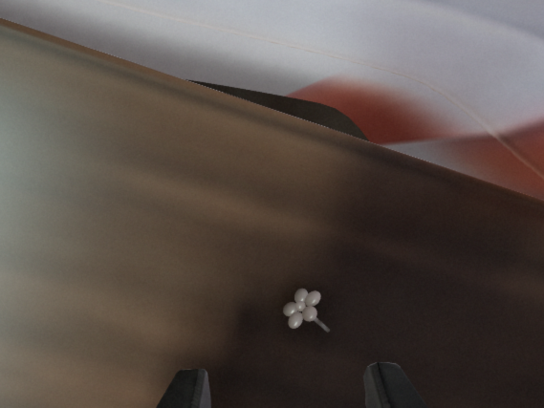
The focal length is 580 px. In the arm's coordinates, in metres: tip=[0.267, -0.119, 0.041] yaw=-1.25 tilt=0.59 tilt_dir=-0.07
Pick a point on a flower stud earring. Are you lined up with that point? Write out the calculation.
Flower stud earring: at (302, 299)
Where the gripper would land: (233, 317)
Error right in the image: about 0.017 m
Error up in the image: about 0.005 m
Image right, in the arm's axes = (cos(yaw), sin(yaw)) = (cos(-1.25), sin(-1.25)) = (0.315, -0.949)
Image up, in the arm's axes = (-sin(yaw), cos(yaw)) = (0.949, 0.315)
Move = error right * image right + error up * image up = 0.017 * (0.315, -0.949) + 0.005 * (0.949, 0.315) = (0.010, -0.015) m
Goal = tip + move = (0.267, -0.119) + (0.010, -0.015) = (0.277, -0.134) m
Distance to move = sqrt(0.010^2 + (-0.015)^2) = 0.018 m
Lined up (within 0.02 m)? 0.018 < 0.02, so yes
